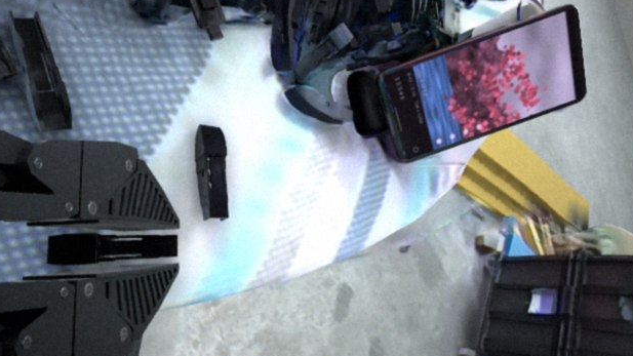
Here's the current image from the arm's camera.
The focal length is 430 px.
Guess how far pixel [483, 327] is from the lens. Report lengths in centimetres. 158.0
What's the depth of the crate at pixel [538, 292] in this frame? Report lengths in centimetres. 148.3
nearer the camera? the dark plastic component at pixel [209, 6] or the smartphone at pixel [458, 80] dark plastic component
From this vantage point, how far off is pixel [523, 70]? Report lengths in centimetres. 32.2
